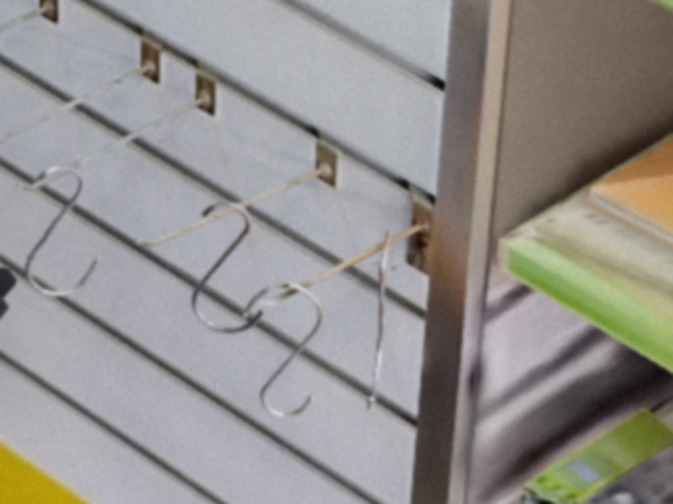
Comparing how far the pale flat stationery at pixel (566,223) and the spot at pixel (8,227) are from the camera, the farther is the spot at pixel (8,227).
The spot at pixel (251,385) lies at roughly 2.82m from the camera.
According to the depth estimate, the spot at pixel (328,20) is 2.57m from the camera.
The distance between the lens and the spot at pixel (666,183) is 2.58m.
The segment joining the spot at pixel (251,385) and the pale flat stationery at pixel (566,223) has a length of 0.37m.
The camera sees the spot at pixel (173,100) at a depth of 2.74m.
